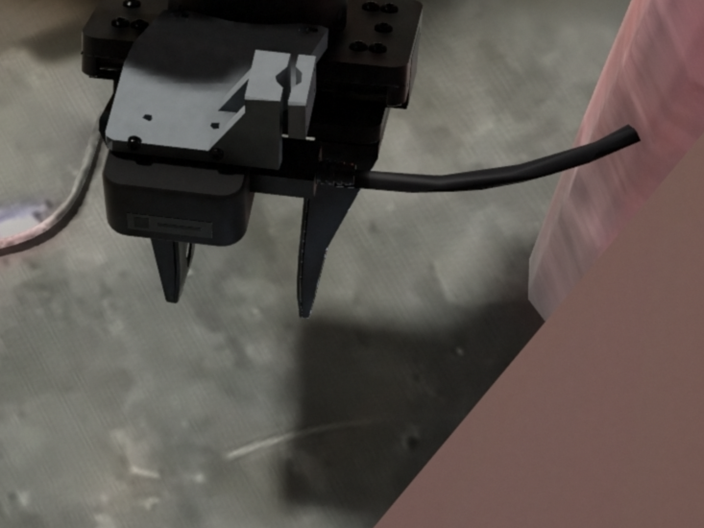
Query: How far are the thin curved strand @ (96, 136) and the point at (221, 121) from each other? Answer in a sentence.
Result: The real-world distance between the thin curved strand @ (96, 136) and the point at (221, 121) is approximately 24.7 cm.
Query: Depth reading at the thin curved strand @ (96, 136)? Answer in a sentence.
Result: Relative to the camera, the thin curved strand @ (96, 136) sits at a depth of 99.2 cm.
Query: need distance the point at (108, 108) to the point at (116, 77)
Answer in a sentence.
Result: The point at (116, 77) lies at a distance from the point at (108, 108) of about 1.1 cm.
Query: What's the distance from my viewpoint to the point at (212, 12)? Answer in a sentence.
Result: Along the camera's viewing axis, the point at (212, 12) is 79.9 cm out.
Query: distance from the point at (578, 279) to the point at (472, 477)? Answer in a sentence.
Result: Between the point at (578, 279) and the point at (472, 477), the distance is 45.6 cm.
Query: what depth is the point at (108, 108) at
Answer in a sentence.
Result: The photo places the point at (108, 108) at a depth of 81.9 cm.
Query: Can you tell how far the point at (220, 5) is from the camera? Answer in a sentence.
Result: In this image, the depth of the point at (220, 5) is roughly 79.6 cm.
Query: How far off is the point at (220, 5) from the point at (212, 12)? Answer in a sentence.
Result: The estimated distance from the point at (220, 5) to the point at (212, 12) is 0.4 cm.
